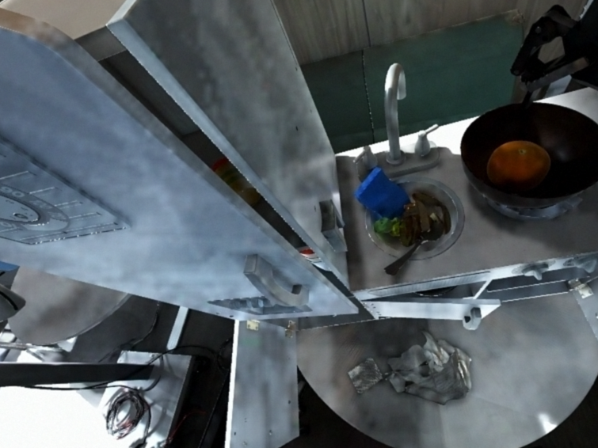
Tell me the distance from the viewpoint to the brown strip located at (445, 222). Answer in centimeters. Answer in a sentence.
The camera is 40.9 cm from the brown strip located at (445, 222).

depth of the crumpled cloth located at (439, 373)
Answer in centimeters. Tell me briefly.
Roughly 59.2 cm from the viewpoint.

hey which is further back, the spoon located at (401, 261) or the surface at (310, 256)
Answer in a sentence.
I think the surface at (310, 256).

